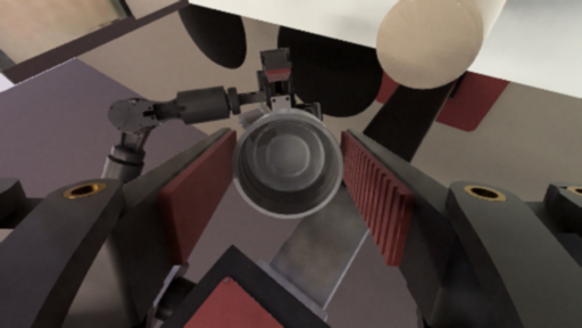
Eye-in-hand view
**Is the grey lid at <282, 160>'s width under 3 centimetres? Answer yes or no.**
No

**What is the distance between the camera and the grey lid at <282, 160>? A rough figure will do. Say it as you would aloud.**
Fourteen centimetres

